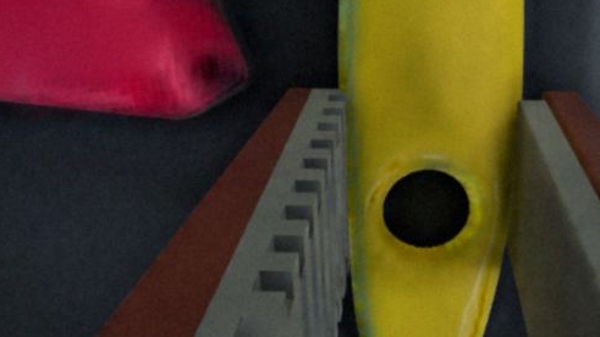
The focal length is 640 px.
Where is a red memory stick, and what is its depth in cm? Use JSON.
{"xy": [133, 65], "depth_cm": 6.9}
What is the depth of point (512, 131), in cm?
6.9
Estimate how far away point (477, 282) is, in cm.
7.0
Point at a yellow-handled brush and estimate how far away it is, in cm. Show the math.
Location: (411, 313)
Edge pixels: (347, 96), (521, 96)
Apparent size = 521 − 347 = 174 px
Physical size ≈ 1.9 cm
Distance = focal length × physical size ÷ apparent size = 640 × 1.9 ÷ 174 = 7.0 cm
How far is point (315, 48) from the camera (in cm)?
7.5
